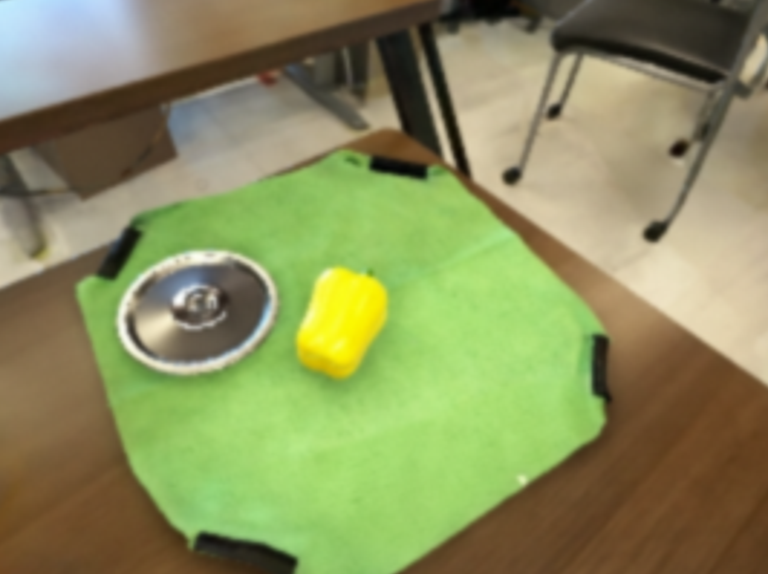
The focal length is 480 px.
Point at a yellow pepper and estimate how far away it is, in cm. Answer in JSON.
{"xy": [333, 310], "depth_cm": 26.7}
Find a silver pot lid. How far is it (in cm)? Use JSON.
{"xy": [235, 315], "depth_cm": 30.6}
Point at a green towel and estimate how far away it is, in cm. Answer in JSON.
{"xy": [480, 411], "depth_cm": 27.9}
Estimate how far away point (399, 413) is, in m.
0.275
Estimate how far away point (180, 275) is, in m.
0.325
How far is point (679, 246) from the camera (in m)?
1.436
